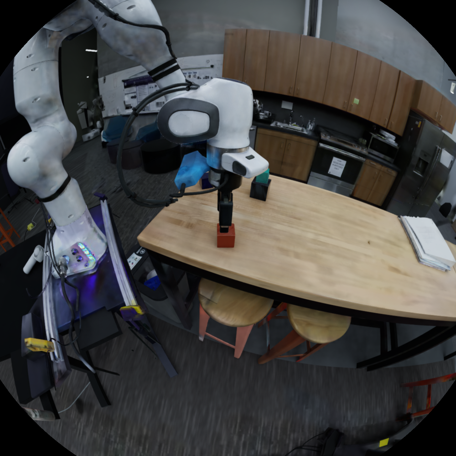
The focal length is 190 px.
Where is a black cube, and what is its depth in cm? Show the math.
Position in the image: (263, 191)
Endpoints: (250, 186), (269, 190)
Span in pixels = sqrt((269 - 250)**2 + (190 - 186)**2) = 19 px
Actual span ~ 7.6 cm
Distance from the camera = focal length * actual span / span in pixels = 190 * 7.6 / 19 = 76.0 cm
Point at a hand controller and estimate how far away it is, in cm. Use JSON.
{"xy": [39, 256], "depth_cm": 41.1}
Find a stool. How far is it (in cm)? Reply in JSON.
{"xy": [327, 328], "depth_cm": 63.4}
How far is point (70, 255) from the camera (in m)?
0.391
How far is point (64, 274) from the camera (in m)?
0.345
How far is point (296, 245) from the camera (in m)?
0.561
